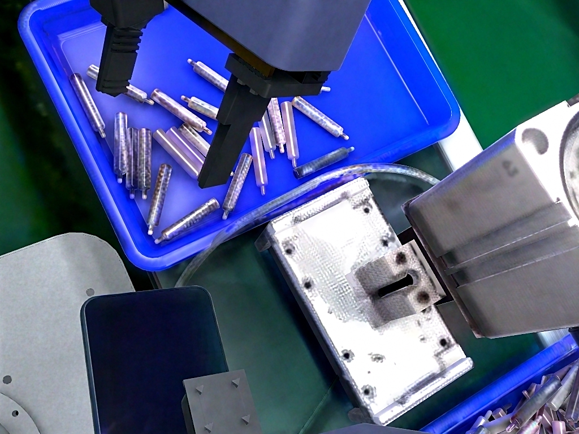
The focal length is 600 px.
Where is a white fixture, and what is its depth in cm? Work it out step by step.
Location: (361, 297)
Opposite edges: (312, 200), (422, 401)
Size in the image = sqrt((422 - 312)**2 + (401 - 200)**2) = 229 px
Actual size ~ 17.8 cm
Distance from the camera = focal length * actual size / size in the image = 600 * 17.8 / 229 = 46.6 cm
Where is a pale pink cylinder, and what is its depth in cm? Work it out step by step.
Location: (262, 182)
Opposite edges: (254, 127), (264, 195)
Size in the image = sqrt((264 - 254)**2 + (195 - 127)**2) = 69 px
Actual size ~ 6.5 cm
Distance from the camera = focal length * actual size / size in the image = 600 * 6.5 / 69 = 56.5 cm
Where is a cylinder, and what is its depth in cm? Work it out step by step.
Location: (89, 102)
Opposite edges: (73, 73), (104, 137)
Size in the image = sqrt((104 - 73)**2 + (137 - 73)**2) = 71 px
Actual size ~ 6.6 cm
Distance from the camera = focal length * actual size / size in the image = 600 * 6.6 / 71 = 55.8 cm
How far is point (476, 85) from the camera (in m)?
0.65
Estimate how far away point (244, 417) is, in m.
0.24
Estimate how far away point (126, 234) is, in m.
0.49
